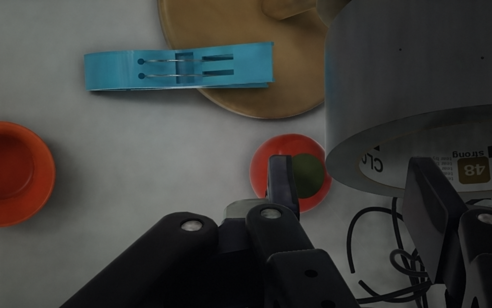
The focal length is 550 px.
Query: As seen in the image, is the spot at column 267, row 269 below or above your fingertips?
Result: below
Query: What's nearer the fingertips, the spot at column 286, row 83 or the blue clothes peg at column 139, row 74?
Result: the blue clothes peg
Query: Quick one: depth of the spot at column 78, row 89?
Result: 350 millimeters
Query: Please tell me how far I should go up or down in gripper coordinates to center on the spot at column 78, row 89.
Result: 21 millimeters down
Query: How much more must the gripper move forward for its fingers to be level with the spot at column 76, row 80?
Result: 180 millimeters
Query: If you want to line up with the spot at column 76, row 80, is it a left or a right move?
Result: left
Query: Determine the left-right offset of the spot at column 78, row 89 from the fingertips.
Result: 145 millimeters to the left
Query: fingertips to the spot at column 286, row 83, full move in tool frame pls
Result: 10 millimeters to the left; 29 millimeters down; 225 millimeters forward
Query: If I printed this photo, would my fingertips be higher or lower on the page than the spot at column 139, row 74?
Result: lower
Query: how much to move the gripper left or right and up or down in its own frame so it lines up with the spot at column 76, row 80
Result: 146 millimeters to the left; 16 millimeters down
